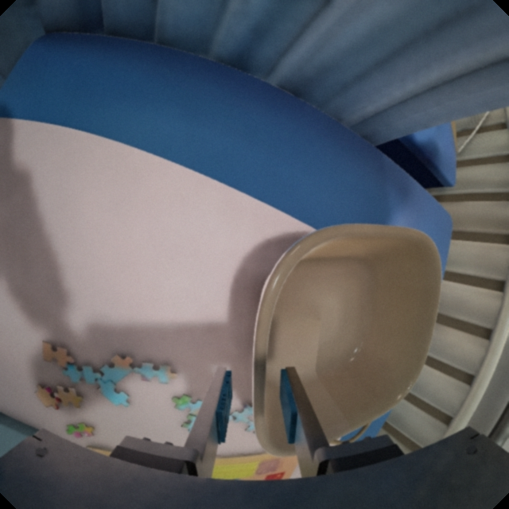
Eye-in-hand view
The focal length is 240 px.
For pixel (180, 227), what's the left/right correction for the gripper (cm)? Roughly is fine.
6 cm to the left
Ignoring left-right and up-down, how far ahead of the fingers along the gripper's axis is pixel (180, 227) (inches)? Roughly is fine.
2 in
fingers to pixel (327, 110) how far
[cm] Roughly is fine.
30 cm
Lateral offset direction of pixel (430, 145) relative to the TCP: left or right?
Right
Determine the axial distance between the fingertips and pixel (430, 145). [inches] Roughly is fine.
7 in
